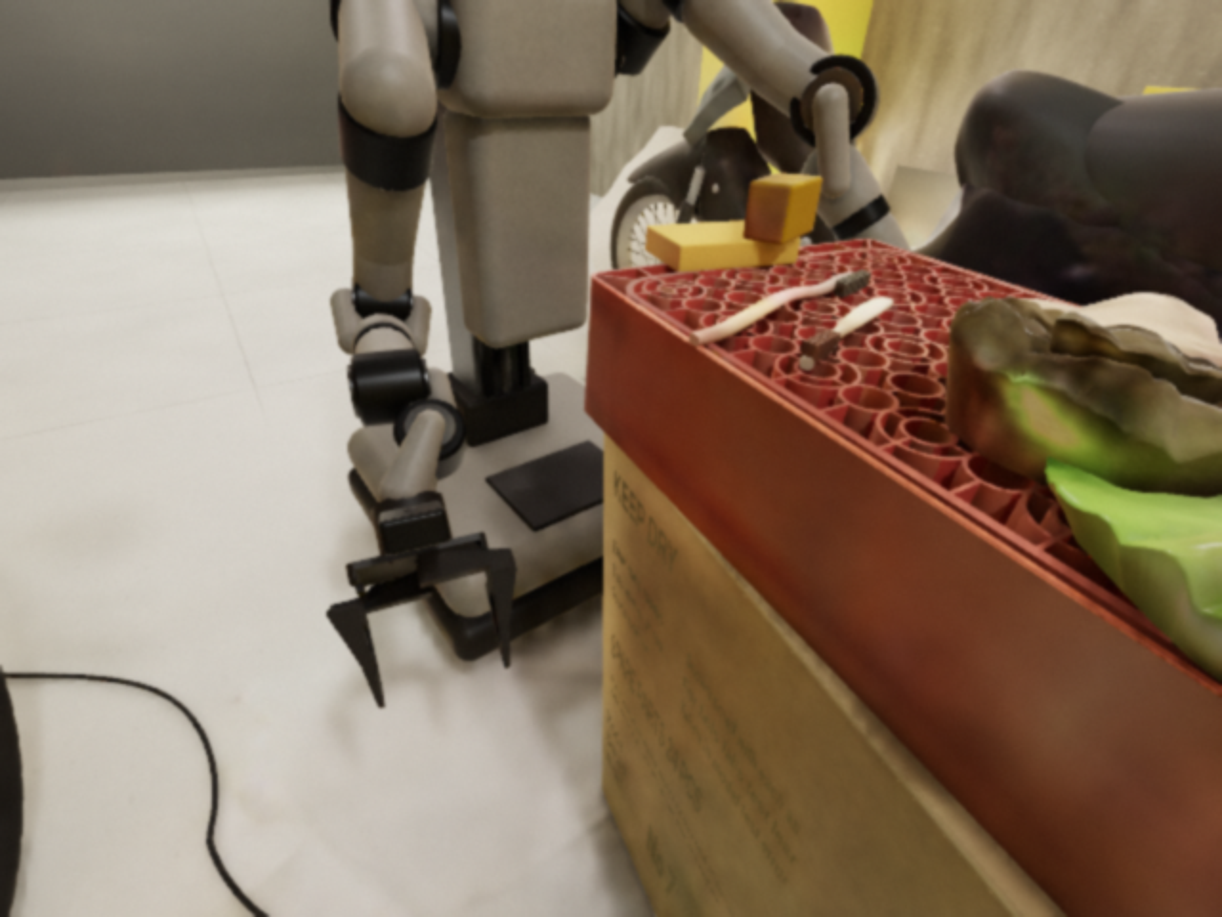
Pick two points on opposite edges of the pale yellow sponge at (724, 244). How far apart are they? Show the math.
Actual span ≈ 12.6 cm
Endpoints: (645, 249), (799, 241)
Apparent span = √((799 - 645)² + (249 - 241)²) = 154 px
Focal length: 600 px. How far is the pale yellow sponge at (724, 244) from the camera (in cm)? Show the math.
Distance = focal length × actual span / apparent span = 600 × 12.6 / 154 = 49.1 cm
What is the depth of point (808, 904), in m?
0.35
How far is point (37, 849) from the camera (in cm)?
67.9
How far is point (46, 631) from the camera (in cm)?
92.1
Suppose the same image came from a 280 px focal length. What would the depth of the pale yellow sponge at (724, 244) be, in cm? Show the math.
Distance = focal length × actual span / apparent span = 280 × 12.6 / 154 = 22.9 cm
